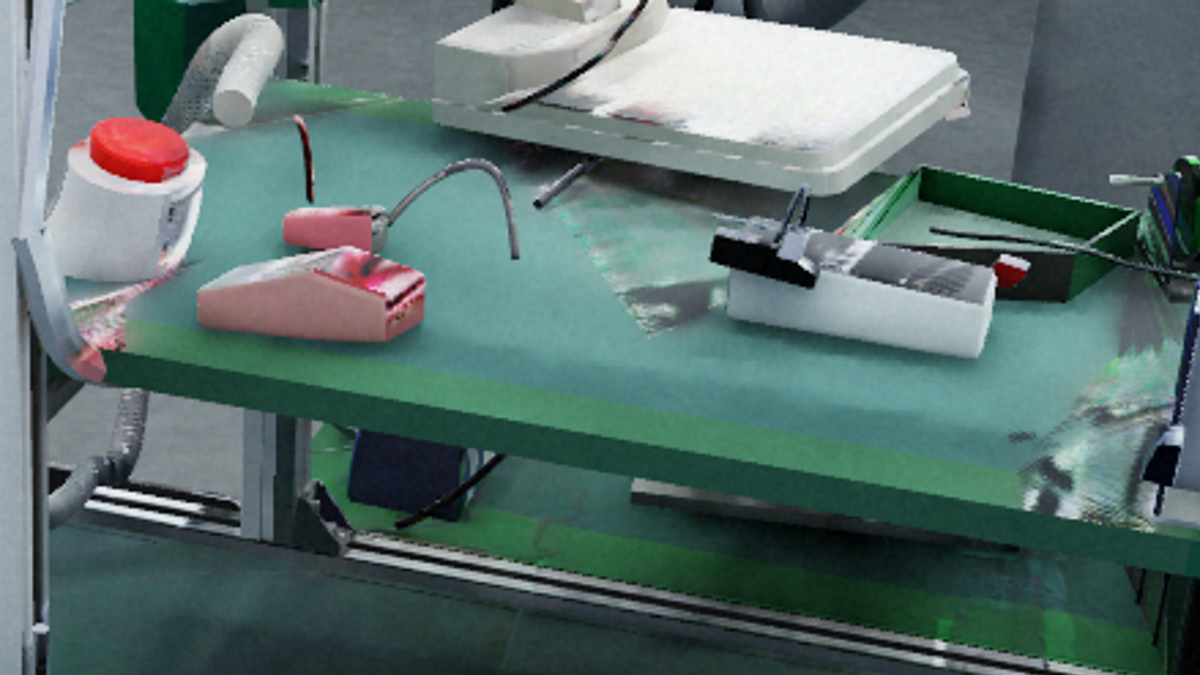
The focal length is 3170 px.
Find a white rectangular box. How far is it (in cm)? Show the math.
Position in the image: (848, 269)
Edges: (713, 241), (994, 289)
Span in pixels = sqrt((994 - 713)^2 + (289 - 241)^2) = 285 px
True span ≈ 16.3 cm
Distance = focal length * true span / span in pixels = 3170 * 16.3 / 285 = 181.3 cm
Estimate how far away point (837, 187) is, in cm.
189.9
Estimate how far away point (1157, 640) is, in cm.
225.8
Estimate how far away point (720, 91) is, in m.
1.990
